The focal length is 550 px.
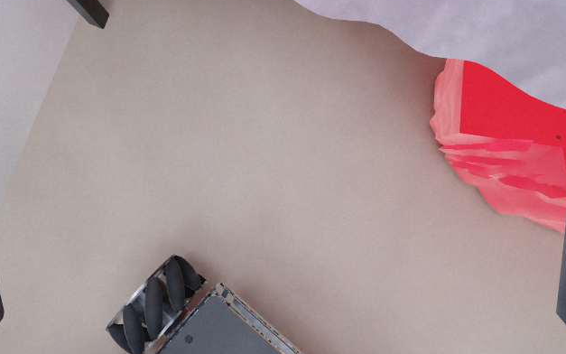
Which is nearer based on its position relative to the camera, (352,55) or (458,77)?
(458,77)

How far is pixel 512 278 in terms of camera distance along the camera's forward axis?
3.151 ft

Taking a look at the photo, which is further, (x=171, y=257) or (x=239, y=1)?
(x=239, y=1)

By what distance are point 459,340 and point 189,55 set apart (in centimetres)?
68.8

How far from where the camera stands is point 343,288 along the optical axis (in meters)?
0.951

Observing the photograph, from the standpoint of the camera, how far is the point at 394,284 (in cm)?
95.4

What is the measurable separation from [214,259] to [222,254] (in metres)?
0.017

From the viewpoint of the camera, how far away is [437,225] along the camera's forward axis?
3.155 feet

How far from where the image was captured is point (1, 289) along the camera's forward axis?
93.3 centimetres

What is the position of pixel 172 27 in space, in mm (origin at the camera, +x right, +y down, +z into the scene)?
(-195, -264, 967)

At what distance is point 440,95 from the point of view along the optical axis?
2.640 ft

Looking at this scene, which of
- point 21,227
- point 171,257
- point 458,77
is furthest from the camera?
point 21,227

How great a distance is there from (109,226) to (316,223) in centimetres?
36.1

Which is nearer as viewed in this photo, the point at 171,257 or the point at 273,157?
the point at 171,257

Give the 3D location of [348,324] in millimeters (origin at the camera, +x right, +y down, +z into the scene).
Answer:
(115, 257, 947)

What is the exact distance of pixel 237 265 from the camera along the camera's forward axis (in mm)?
947

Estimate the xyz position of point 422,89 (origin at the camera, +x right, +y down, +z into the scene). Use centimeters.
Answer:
(24.6, -15.4, 97.4)

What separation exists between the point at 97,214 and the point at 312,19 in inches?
20.16

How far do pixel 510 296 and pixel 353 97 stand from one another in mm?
443

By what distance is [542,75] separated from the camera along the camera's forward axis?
339mm

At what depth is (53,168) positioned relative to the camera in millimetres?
947

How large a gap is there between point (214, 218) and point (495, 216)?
493 millimetres

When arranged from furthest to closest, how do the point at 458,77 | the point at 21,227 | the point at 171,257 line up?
the point at 21,227 → the point at 171,257 → the point at 458,77
